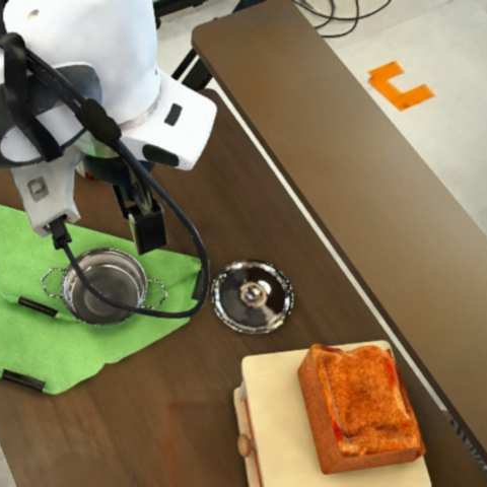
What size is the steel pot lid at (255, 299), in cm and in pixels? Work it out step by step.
Actual span ≈ 9.8 cm
Endpoints: (223, 267), (281, 325)
Apparent span = √((281 - 223)² + (325 - 267)²) = 82 px
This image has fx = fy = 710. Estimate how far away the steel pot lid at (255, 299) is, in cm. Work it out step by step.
Depth = focal length · actual span / apparent span = 710 · 9.8 / 82 = 84.9 cm
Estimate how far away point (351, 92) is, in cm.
84.2
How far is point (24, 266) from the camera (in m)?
0.856
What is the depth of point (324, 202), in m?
0.765
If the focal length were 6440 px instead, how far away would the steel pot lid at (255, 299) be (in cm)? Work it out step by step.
Depth = focal length · actual span / apparent span = 6440 · 9.8 / 82 = 769.7 cm
